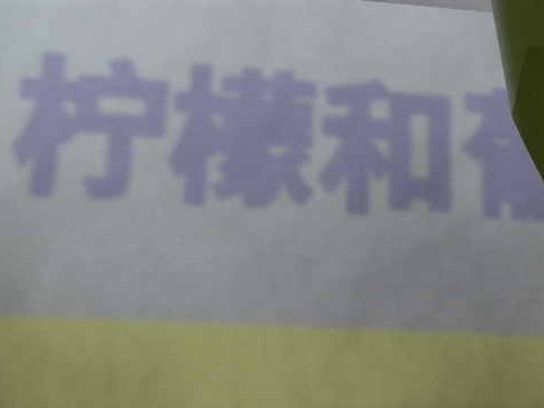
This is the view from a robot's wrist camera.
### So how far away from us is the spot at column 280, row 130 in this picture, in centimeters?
About 11.0 centimeters.

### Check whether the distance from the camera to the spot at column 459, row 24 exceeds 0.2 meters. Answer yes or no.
No.

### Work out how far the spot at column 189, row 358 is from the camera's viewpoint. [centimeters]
It's roughly 10.4 centimeters from the lens.

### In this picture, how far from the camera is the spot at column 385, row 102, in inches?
Close to 4.4 inches.

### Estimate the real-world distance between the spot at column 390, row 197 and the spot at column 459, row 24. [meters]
Straight line: 0.028 meters.

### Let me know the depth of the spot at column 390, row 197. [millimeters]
Somewhere near 111 millimeters.

